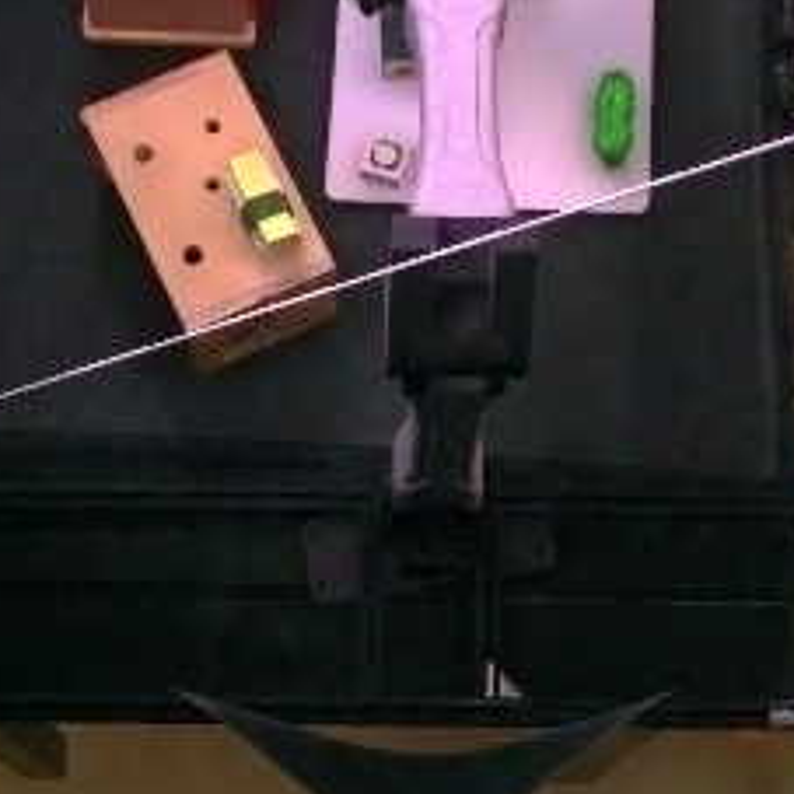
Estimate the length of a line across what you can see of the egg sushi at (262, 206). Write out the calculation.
Actual size ≈ 8.1 cm
Edge pixels: (241, 156), (282, 251)
Size in pixels = √((282 - 241)² + (251 - 156)²) = 103 px
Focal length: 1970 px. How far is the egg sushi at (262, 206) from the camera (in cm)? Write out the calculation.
Depth = focal length · actual size / size in pixels = 1970 · 8.1 / 103 = 154.9 cm
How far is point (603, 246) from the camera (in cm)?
167.8
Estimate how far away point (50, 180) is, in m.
1.68
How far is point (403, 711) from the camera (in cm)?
154.7
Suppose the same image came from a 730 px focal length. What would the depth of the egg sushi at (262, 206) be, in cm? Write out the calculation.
Depth = focal length · actual size / size in pixels = 730 · 8.1 / 103 = 57.4 cm
